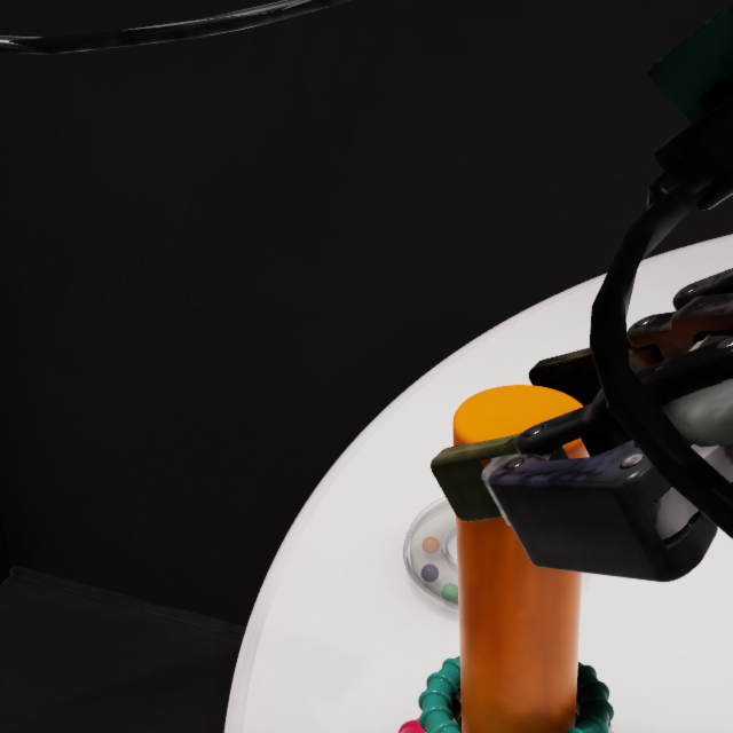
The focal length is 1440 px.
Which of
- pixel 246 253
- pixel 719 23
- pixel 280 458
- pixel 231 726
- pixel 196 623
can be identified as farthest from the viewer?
pixel 196 623

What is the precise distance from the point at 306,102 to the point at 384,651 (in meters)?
1.202

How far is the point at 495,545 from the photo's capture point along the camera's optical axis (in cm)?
42.2

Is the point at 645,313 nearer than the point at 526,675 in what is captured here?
No

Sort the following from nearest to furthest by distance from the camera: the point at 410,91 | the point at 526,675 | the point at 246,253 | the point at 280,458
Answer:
the point at 526,675 → the point at 410,91 → the point at 246,253 → the point at 280,458

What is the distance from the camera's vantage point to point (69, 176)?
1957 mm

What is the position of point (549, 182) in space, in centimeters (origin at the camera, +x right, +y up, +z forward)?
(20.9, 21.0, 165.0)

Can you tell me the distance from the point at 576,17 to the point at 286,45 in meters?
0.361

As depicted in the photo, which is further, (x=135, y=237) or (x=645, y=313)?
(x=135, y=237)

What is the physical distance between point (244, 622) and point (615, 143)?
1.032 metres

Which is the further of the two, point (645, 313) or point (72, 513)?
point (72, 513)

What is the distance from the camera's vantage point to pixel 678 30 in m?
1.500

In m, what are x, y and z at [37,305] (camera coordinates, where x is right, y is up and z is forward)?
(-0.480, 0.089, 2.104)

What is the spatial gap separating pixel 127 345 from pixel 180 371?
89mm

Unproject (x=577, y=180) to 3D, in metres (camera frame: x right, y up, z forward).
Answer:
(0.239, 0.211, 1.633)

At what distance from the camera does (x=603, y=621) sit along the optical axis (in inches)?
24.73

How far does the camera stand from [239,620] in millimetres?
2252

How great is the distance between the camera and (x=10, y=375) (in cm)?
220.2

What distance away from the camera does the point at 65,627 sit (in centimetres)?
230.7

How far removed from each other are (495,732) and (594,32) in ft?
3.930

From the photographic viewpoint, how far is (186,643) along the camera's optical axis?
7.390ft

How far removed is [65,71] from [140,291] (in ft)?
1.042

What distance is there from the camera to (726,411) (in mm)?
333
